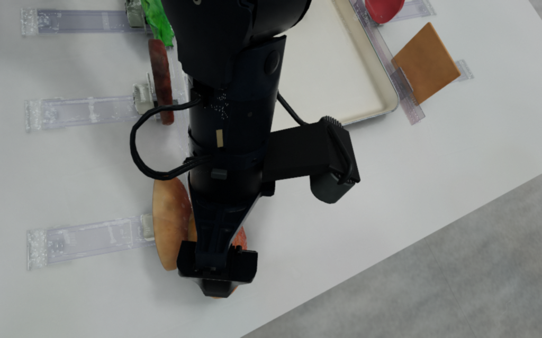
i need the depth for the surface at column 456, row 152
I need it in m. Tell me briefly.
Roughly 0.498 m from the viewpoint.

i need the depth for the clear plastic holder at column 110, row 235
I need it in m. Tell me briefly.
Roughly 0.332 m from the viewpoint.

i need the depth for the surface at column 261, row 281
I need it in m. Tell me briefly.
Roughly 0.362 m from the viewpoint.

